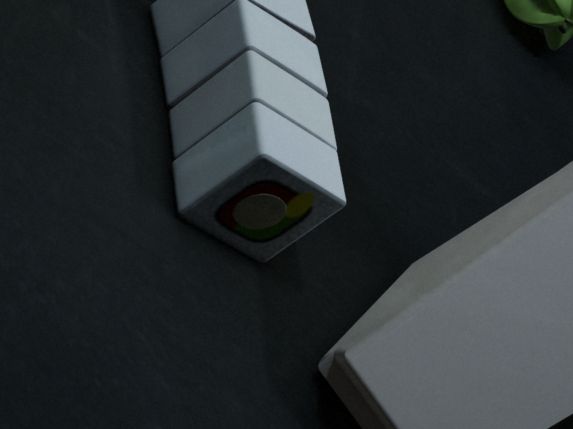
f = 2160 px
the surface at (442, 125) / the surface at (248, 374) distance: 22.2 cm
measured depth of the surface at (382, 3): 83.7 cm
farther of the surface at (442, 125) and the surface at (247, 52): the surface at (442, 125)
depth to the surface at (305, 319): 66.5 cm
